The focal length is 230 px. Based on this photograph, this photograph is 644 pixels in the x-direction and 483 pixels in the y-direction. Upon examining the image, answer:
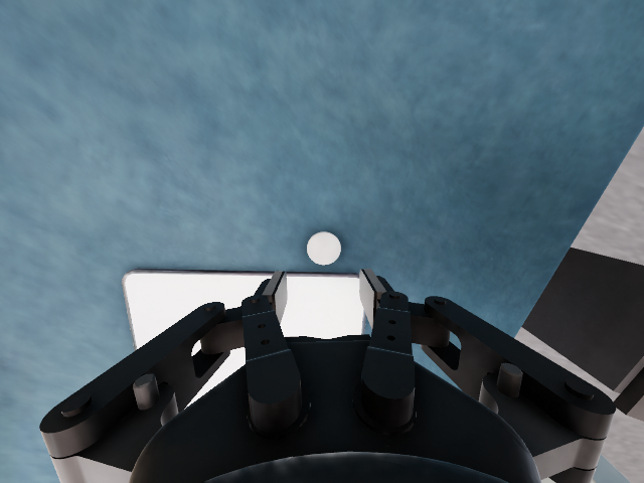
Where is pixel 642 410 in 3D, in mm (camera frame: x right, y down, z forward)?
(339, 178, 243)

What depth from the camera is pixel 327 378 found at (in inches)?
2.51

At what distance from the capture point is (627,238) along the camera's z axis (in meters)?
0.967

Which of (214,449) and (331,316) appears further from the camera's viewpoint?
(331,316)

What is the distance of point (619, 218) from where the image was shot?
945 mm

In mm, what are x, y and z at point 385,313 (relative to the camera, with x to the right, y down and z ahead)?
(24, 27, 85)

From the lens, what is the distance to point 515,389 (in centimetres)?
6.4

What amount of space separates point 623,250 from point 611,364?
1199mm

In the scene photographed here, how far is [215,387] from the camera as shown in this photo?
6.2cm

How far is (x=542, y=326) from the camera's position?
338 mm

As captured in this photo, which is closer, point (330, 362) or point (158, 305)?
point (330, 362)

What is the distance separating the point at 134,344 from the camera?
218 millimetres

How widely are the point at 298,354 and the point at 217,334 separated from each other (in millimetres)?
45

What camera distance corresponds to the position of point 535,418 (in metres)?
0.059

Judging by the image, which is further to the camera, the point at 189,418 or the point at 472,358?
the point at 472,358

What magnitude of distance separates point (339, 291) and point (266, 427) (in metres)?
0.163

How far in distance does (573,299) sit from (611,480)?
261mm
